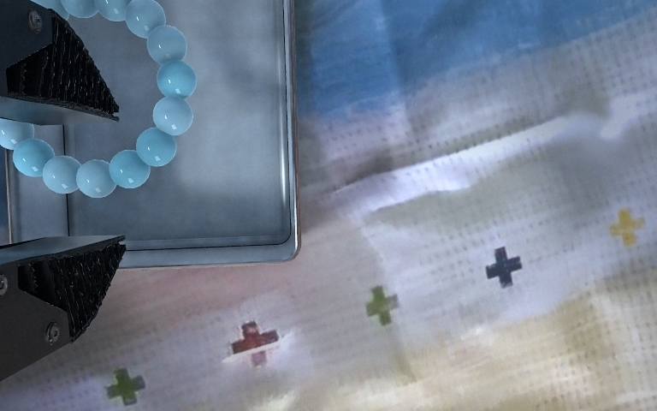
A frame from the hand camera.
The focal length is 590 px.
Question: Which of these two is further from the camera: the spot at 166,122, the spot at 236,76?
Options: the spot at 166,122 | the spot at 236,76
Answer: the spot at 236,76

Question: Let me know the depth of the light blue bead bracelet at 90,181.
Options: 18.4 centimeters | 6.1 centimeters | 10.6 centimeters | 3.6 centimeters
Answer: 18.4 centimeters

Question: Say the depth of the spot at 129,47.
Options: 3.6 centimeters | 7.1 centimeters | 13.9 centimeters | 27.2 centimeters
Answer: 27.2 centimeters

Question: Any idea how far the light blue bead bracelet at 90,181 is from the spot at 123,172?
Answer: 1.1 centimeters

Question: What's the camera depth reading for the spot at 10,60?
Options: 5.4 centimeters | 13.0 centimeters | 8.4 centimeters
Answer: 13.0 centimeters

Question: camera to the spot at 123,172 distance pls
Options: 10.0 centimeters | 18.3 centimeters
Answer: 18.3 centimeters

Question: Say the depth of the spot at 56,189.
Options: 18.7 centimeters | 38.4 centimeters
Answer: 18.7 centimeters

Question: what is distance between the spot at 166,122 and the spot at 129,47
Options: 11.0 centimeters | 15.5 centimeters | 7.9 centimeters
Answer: 11.0 centimeters

